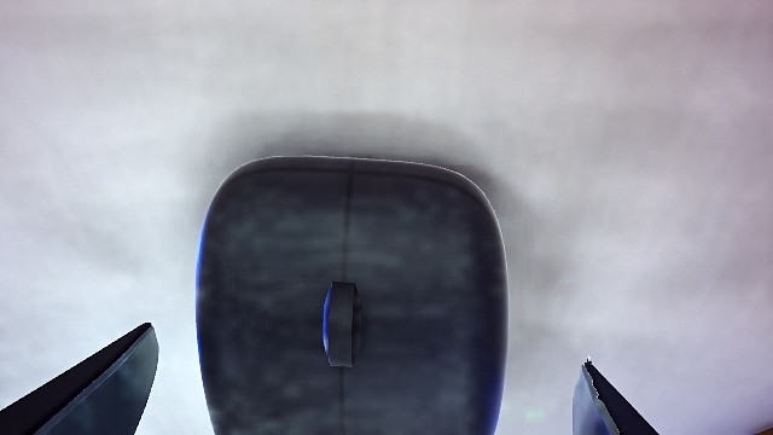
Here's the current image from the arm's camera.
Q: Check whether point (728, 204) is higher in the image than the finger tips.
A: Yes.
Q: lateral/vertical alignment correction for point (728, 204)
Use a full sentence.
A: To line the gripper up with point (728, 204), it should move 6.7 centimeters right and 3.7 centimeters up.
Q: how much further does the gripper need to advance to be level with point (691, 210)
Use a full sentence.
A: Ignoring sideways offset, point (691, 210) is ahead of the fingertips along the tool axis by 0.9 centimeters.
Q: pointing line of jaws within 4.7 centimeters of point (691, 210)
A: no
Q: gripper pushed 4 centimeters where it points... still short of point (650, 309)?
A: no
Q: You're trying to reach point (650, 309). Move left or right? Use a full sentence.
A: Horizontally, point (650, 309) is offset from the gripper to the right.
